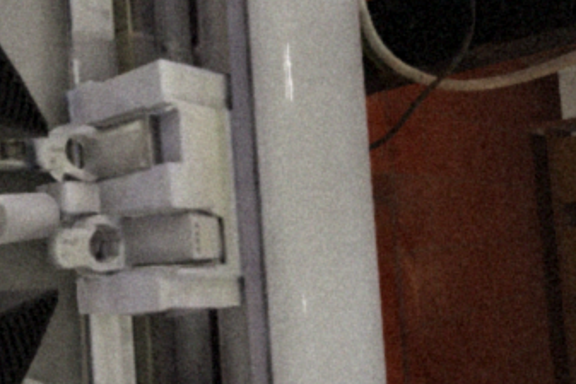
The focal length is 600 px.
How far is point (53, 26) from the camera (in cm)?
27.8
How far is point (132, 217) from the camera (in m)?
0.26
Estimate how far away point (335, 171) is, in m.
0.25
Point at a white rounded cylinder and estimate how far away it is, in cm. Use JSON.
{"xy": [2, 226], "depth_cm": 21.9}
